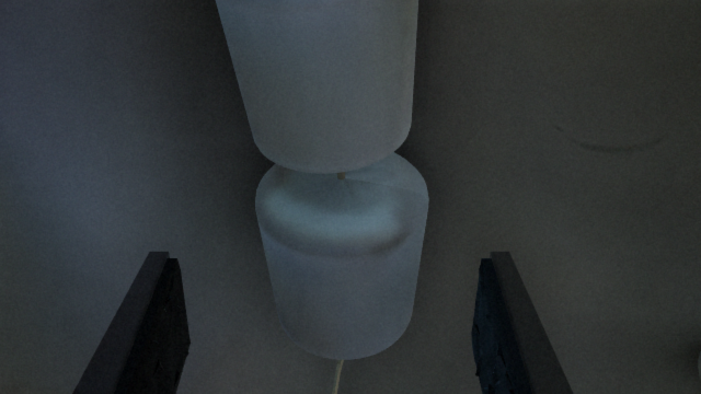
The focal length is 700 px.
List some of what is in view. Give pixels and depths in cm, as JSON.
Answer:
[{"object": "white candle", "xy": [354, 243], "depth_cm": 13.9}]

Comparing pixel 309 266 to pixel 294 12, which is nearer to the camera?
pixel 294 12

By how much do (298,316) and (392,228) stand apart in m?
0.033

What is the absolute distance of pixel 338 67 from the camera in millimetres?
119

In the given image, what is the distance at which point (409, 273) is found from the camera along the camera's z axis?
15.3 cm

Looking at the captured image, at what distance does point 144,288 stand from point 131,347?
1.6cm

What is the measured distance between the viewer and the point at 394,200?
0.146m

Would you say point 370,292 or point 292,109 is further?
point 370,292

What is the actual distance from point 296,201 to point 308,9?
0.153ft

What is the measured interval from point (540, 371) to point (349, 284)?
0.146 ft

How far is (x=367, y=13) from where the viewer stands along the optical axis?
11.5cm

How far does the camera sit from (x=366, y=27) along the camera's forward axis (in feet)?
0.381

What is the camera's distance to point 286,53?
118 mm

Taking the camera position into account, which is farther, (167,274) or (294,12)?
(167,274)

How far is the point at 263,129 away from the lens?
0.439 ft

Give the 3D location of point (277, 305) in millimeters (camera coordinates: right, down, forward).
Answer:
(-17, 26, 165)

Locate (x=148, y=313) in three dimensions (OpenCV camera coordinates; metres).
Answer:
(-0.037, 0.022, 0.129)

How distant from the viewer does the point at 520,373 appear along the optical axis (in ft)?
0.381
